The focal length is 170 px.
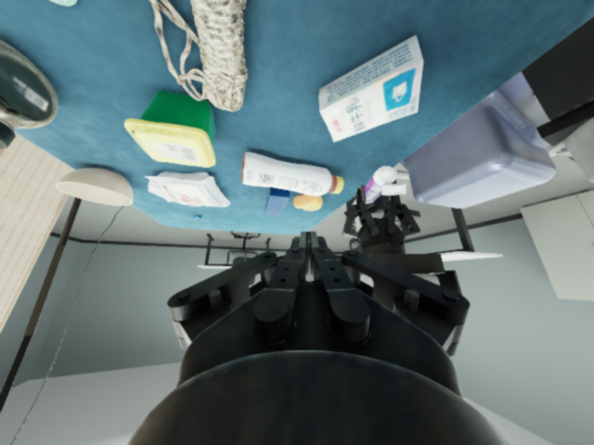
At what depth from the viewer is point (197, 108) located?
22.8 cm

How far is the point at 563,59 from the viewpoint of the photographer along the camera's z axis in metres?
0.267

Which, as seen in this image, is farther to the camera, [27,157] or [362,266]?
[27,157]

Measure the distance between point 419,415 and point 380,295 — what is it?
0.248 feet

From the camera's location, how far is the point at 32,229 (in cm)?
85.9

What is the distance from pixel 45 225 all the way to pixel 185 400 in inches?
63.80

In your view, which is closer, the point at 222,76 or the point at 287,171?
the point at 222,76

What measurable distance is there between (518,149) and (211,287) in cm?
58.9

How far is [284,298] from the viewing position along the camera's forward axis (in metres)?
0.062

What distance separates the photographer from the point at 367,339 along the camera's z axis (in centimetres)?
5.4

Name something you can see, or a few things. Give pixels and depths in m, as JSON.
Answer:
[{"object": "white bottle", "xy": [257, 169], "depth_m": 0.319}, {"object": "yellow lidded green box", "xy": [170, 101], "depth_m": 0.222}, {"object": "dark brown pole", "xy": [43, 298], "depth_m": 0.609}, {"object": "beige braided rope", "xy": [231, 68], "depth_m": 0.177}, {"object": "white snack bag", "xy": [172, 185], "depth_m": 0.407}]

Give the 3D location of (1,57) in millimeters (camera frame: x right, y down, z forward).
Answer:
(-299, -167, 174)

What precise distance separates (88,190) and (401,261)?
68.7cm

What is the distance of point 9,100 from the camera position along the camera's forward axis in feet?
0.593

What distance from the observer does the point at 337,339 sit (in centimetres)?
5.4

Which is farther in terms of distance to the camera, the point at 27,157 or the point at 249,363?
the point at 27,157

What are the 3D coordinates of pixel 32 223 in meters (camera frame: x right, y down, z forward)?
(-1.313, 0.007, 0.858)

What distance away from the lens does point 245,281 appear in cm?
9.3
